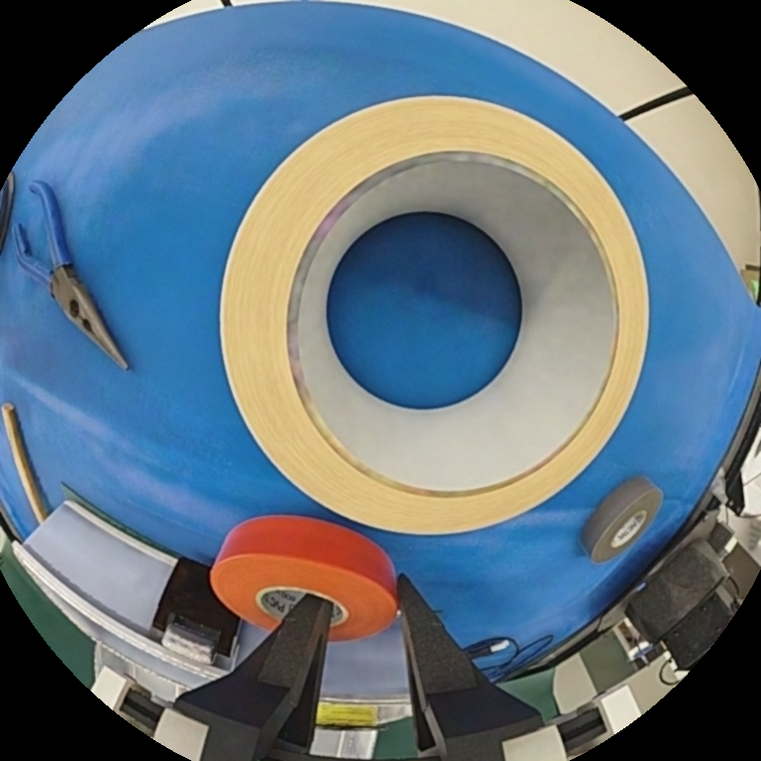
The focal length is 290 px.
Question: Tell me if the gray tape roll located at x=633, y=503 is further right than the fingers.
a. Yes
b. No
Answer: a

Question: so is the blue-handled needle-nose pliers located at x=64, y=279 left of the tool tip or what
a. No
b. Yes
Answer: b

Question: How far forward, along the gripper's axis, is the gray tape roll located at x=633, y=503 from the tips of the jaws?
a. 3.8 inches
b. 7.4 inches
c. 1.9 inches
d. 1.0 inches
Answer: d

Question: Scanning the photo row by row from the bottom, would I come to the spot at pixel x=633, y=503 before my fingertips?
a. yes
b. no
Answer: b

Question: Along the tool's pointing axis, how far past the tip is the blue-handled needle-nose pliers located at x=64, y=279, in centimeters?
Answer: 1.2 centimeters

